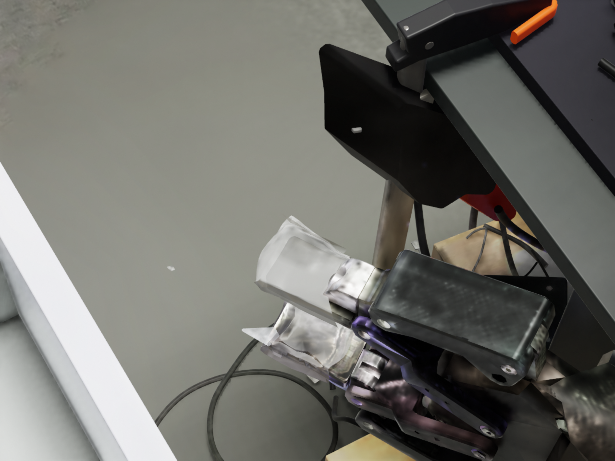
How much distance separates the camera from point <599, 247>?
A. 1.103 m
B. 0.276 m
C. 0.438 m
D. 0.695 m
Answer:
D
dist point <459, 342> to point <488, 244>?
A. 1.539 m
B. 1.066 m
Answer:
B
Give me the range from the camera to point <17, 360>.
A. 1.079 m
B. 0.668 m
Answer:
B
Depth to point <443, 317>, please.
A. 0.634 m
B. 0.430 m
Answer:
B
